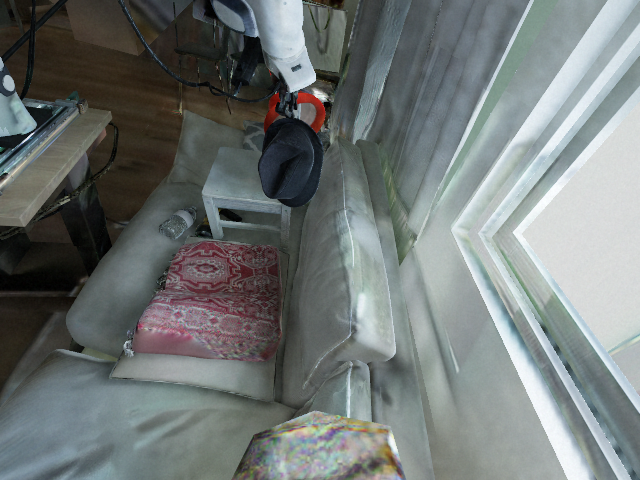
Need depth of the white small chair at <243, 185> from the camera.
1032 mm

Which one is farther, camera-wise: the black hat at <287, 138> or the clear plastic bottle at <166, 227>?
The clear plastic bottle

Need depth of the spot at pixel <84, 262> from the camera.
1059 mm

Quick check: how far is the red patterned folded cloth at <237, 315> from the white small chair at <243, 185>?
456 mm

